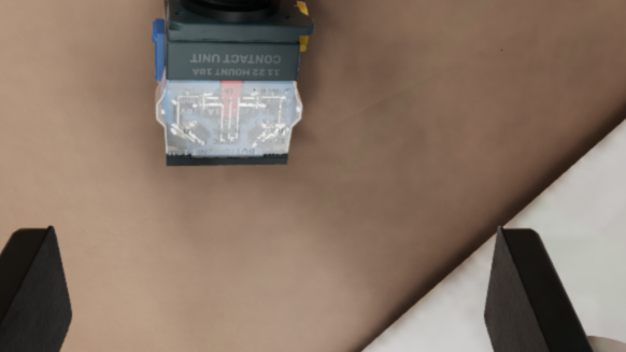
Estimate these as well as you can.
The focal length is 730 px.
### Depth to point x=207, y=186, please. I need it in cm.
23 cm

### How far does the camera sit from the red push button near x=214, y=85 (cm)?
18 cm

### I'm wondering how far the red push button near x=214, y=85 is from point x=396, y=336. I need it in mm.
126 mm

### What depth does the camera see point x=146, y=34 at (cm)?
20 cm

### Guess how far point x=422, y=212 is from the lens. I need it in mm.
253 mm

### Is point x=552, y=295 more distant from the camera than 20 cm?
no

